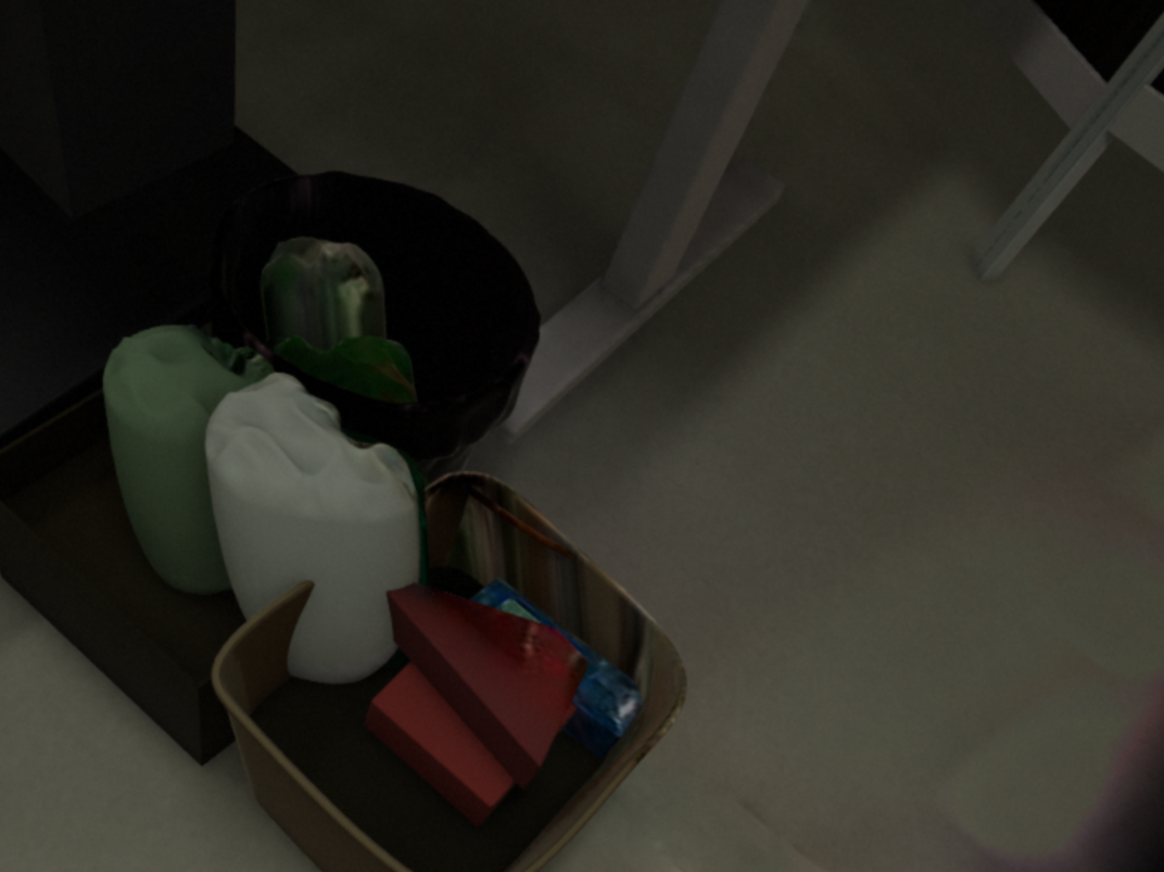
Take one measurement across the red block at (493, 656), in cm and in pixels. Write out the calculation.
Physical size ≈ 8.7 cm
Edges: (444, 700), (534, 621)
Size in the image = √((534 − 444)² + (700 − 621)²) = 120 px
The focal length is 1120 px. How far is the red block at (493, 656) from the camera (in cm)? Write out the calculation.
Distance from the camera = focal length × physical size / size in the image = 1120 × 8.7 / 120 = 81.2 cm
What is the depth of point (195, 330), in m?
0.810
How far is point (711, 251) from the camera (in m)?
1.318
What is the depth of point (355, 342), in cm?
93.7
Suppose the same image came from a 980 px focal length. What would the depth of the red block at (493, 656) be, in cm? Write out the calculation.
Distance from the camera = focal length × physical size / size in the image = 980 × 8.7 / 120 = 71.0 cm
